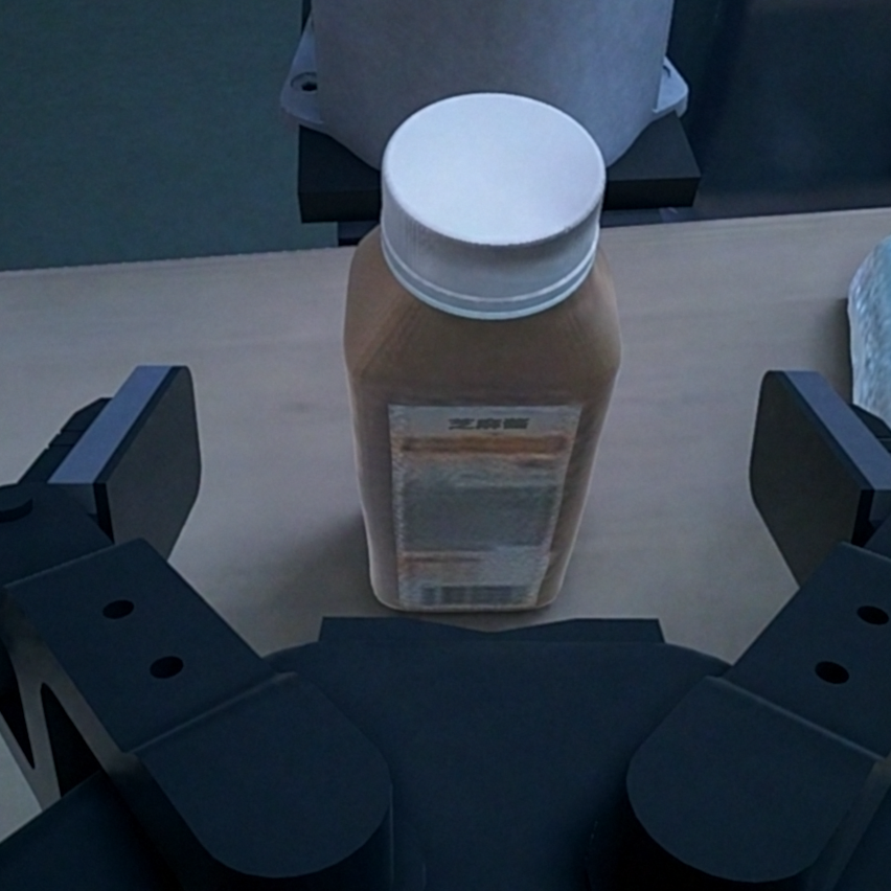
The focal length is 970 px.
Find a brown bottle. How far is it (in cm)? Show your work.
Location: (450, 508)
Endpoints: (351, 413), (601, 435)
Size in pixels = sqrt((601 - 351)^2 + (435 - 413)^2) = 251 px
Physical size: about 5.6 cm
Depth = focal length * physical size / size in pixels = 970 * 5.6 / 251 = 21.6 cm
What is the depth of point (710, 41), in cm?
55.8
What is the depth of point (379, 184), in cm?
40.4
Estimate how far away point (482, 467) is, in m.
0.224
